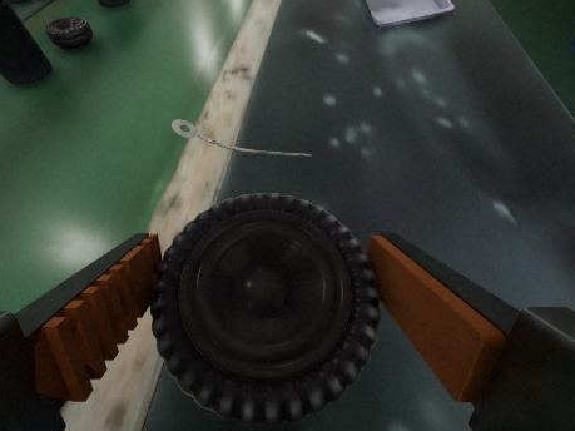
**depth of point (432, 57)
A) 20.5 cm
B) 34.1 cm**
B

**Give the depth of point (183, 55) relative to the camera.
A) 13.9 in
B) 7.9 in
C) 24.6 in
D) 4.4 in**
A

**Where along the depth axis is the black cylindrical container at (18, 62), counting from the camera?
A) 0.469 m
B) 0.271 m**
B

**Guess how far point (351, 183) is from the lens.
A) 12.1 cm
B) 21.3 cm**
B

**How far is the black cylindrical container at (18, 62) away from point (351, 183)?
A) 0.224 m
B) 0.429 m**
B

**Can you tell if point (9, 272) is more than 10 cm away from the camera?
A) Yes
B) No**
A

